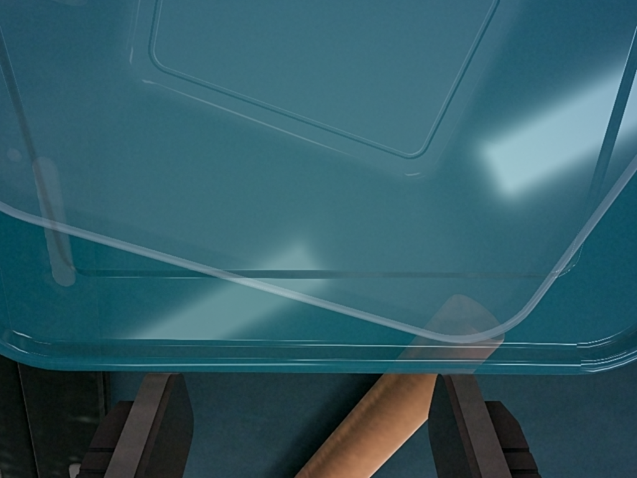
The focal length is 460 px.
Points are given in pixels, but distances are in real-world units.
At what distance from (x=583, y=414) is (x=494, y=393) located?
0.150ft

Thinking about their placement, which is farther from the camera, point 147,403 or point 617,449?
point 617,449

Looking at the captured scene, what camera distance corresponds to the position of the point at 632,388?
0.671ft

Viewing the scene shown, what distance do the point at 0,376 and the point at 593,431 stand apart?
0.264 metres

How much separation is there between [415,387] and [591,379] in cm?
8.9

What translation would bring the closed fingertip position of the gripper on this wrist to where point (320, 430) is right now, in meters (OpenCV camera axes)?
(0.003, 0.054, 0.119)

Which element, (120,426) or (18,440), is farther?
(18,440)

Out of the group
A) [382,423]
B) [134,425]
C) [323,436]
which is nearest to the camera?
[134,425]

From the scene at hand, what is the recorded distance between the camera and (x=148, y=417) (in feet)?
0.284

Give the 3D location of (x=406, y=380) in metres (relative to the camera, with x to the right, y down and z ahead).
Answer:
(0.034, 0.054, 0.176)

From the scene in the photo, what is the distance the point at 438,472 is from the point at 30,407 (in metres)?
0.174

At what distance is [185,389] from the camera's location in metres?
0.101

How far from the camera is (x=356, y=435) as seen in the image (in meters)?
0.191

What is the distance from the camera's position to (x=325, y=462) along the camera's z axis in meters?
0.204

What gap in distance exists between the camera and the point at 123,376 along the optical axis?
202 millimetres

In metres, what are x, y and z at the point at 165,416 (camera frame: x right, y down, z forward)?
(-0.030, 0.034, 0.088)

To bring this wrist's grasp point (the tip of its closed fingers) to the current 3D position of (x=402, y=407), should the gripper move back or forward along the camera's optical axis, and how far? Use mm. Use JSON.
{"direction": "forward", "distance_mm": 77}

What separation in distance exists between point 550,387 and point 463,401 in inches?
5.58

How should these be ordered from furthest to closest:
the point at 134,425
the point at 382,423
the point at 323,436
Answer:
the point at 323,436 → the point at 382,423 → the point at 134,425

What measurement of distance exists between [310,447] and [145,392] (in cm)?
15.5

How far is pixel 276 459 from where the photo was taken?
0.755ft

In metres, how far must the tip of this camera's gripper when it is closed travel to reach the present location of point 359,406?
0.103

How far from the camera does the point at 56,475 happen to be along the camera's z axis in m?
0.213

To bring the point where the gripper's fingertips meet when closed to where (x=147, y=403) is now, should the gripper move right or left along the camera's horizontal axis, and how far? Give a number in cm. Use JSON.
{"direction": "left", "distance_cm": 3.2}

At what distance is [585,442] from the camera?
0.730ft

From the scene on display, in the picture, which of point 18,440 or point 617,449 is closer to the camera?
point 18,440

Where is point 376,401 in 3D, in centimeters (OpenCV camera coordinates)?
(2.3, 6.6, 18.6)
